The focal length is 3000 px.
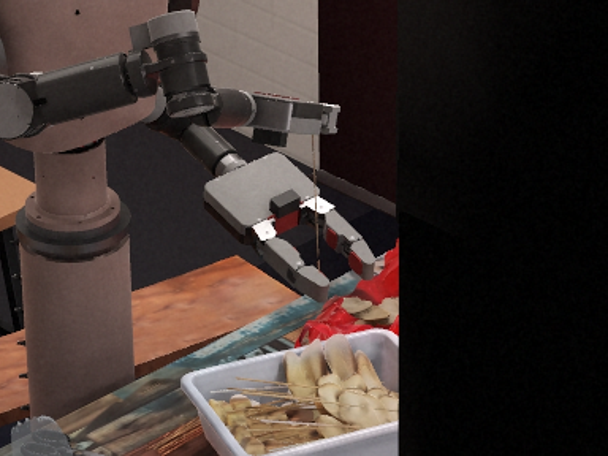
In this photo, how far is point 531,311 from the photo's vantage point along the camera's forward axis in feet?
8.776

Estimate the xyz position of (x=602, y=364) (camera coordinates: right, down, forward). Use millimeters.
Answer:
(262, 120, 2631)

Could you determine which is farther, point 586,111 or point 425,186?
point 425,186

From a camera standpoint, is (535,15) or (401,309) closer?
(535,15)

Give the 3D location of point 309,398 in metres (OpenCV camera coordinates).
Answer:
(0.007, 0.229, 4.026)

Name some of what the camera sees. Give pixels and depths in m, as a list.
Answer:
- filled skewer (368,414): 4.015 m

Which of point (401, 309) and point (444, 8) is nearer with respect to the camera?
point (444, 8)

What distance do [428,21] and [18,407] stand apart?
2183 mm

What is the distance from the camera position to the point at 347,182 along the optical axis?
6.207 meters

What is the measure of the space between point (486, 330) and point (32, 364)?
1.710 metres

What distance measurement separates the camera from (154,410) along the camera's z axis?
4149mm

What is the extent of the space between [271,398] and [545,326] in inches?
58.12

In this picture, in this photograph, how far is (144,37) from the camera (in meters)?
3.688

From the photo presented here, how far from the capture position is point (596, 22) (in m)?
2.496

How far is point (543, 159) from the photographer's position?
2599 mm

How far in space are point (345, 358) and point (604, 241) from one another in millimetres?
1560

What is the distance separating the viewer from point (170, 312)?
4956 mm

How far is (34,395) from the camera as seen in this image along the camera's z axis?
4365 millimetres
